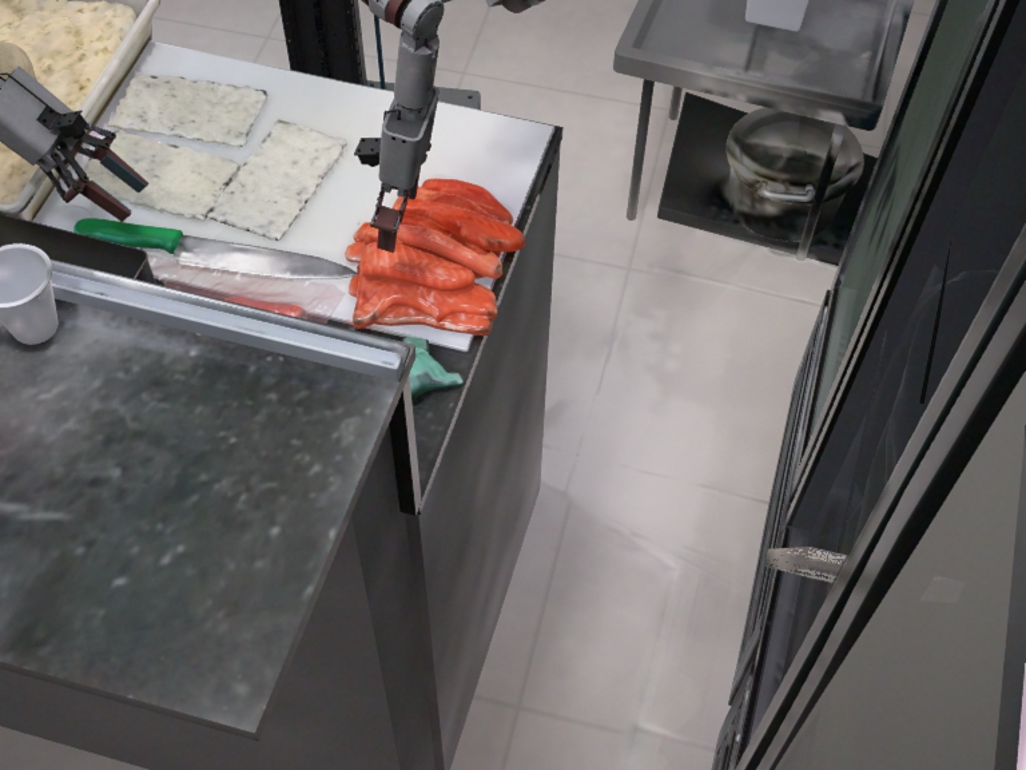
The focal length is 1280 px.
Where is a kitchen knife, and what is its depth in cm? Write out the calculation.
Pixel: (163, 235)
Edge pixels: (73, 226), (339, 278)
Size in pixels = √((339 − 73)² + (278 − 226)²) = 271 px
Physical size ≈ 34.5 cm
Depth = focal length × physical size / size in pixels = 1280 × 34.5 / 271 = 163.0 cm
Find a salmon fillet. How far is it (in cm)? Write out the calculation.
Pixel: (417, 273)
Edge pixels: (362, 256), (475, 278)
Size in pixels = √((475 − 362)² + (278 − 256)²) = 115 px
Physical size ≈ 14.2 cm
Depth = focal length × physical size / size in pixels = 1280 × 14.2 / 115 = 158.1 cm
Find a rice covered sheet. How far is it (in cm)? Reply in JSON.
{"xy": [293, 158], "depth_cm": 170.1}
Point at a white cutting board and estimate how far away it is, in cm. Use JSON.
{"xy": [354, 201], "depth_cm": 167.1}
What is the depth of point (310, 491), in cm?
111.2
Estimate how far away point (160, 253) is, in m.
1.62
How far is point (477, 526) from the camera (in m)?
1.89
